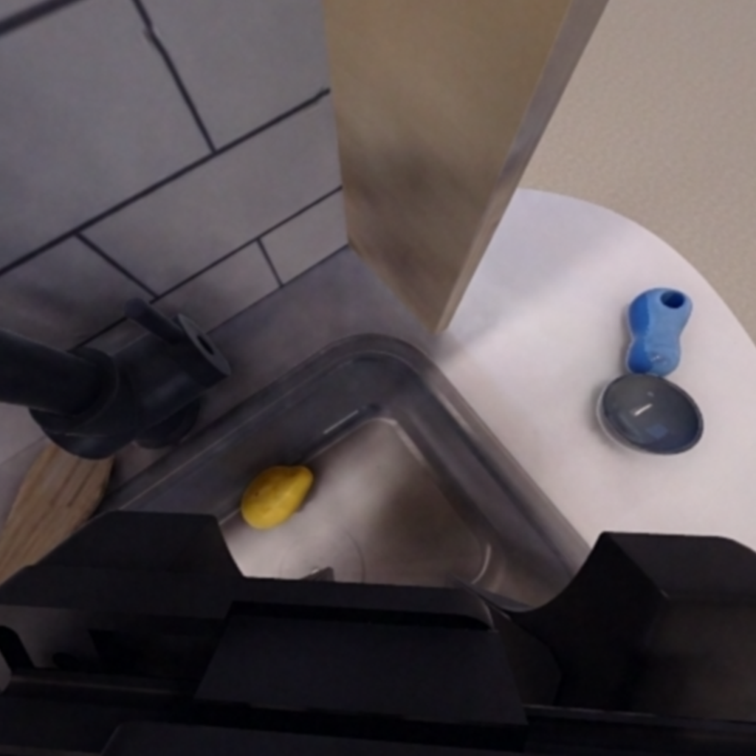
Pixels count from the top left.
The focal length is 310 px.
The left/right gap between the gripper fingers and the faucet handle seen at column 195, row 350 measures 77 mm to the left.
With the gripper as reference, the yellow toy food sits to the left.
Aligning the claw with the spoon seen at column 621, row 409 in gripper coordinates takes 108 mm to the right and 72 mm up.
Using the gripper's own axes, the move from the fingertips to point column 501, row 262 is 59 mm to the right, 139 mm up and 80 mm forward.
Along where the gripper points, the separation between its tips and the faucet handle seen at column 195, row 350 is 8 mm.
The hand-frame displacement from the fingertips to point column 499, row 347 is 54 mm to the right, 98 mm up and 52 mm forward.
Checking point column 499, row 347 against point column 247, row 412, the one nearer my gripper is point column 247, row 412.
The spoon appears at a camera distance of 145 mm.
